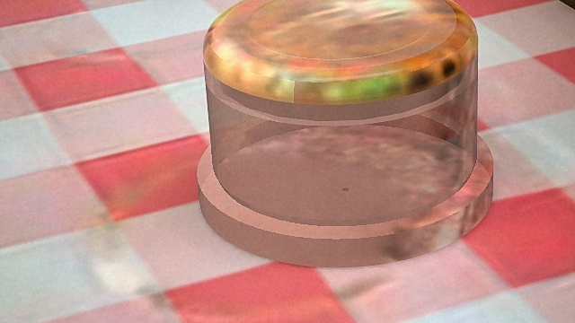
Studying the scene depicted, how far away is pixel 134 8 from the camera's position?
53.8 centimetres

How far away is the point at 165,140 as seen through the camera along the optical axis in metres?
0.43

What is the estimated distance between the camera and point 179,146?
0.43m

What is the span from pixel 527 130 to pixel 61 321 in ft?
0.53

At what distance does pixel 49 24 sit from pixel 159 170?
0.437 ft

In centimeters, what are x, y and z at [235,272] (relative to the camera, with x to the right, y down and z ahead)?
(-1.4, 2.9, 36.4)

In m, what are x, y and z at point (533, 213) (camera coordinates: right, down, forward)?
(0.068, 0.014, 0.383)

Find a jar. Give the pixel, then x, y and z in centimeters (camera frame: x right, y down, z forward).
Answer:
(271, 202), at (-0.4, 1.1, 36.6)

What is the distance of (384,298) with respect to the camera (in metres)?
0.35

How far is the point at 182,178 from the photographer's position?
0.41m

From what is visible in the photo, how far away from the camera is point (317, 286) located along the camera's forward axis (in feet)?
1.17

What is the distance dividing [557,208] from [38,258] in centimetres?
14.3

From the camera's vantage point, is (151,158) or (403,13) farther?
(151,158)

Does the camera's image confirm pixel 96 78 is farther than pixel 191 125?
Yes

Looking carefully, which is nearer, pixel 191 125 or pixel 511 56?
pixel 191 125

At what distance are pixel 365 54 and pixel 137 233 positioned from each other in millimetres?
83

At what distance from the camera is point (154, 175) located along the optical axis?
0.41m

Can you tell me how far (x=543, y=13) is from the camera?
0.51m
